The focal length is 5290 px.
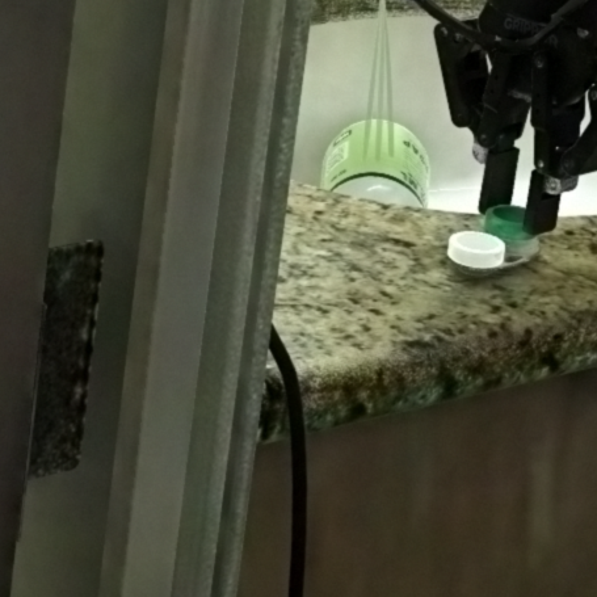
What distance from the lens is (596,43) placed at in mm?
2853

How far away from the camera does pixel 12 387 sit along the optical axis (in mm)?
2473

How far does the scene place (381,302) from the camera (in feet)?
9.335

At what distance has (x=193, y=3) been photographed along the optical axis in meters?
2.506

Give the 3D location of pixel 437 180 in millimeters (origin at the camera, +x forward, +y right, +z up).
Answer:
(3381, 89, 75)

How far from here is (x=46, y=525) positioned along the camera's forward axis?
8.524 ft

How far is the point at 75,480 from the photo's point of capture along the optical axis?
8.528ft

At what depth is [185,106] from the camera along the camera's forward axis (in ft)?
8.295

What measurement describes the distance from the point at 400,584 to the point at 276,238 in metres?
0.350

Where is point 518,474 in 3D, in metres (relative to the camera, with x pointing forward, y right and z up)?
(2.935, 0.122, -0.097)

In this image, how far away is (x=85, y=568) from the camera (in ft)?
8.620

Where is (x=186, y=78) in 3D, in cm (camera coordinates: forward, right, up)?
(252.2, -5.3, 10.5)

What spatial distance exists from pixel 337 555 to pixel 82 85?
451mm

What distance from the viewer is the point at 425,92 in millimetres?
3375
